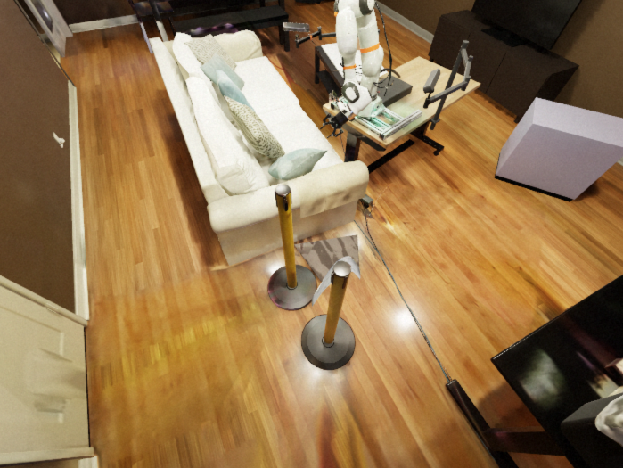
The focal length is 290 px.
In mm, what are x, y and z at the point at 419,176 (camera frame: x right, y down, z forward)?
(1037, -548, 2777)

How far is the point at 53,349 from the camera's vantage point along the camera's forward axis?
5.189 ft

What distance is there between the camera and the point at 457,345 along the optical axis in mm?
1895

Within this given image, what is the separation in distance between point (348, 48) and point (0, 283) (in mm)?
2066

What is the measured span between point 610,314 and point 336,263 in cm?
125.4

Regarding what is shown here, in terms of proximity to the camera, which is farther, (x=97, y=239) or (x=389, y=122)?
(x=97, y=239)

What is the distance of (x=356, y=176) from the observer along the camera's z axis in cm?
188.2

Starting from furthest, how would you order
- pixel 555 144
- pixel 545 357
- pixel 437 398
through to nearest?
pixel 555 144, pixel 437 398, pixel 545 357

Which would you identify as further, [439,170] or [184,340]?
[439,170]

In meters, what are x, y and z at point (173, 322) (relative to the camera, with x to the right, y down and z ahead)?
(-0.931, 0.596, 1.978)

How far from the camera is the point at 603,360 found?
115.0 cm

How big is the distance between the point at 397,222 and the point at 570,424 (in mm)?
1671

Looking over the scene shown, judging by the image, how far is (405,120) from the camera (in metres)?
2.00

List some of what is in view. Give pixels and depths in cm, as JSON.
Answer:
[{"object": "blue pillow", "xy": [290, 168], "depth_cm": 179.9}, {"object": "beige cloth", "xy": [331, 187], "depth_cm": 183.0}, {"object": "sofa back cushion", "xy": [216, 135], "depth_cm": 177.4}, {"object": "belt post", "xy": [336, 336], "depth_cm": 188.6}, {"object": "patterned leaf pillow", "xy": [257, 131], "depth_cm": 182.7}]

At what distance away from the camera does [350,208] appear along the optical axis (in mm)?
2275

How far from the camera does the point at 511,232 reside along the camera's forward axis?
94.97 inches

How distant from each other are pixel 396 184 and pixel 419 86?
82.8cm

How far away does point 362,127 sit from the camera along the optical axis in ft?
6.61
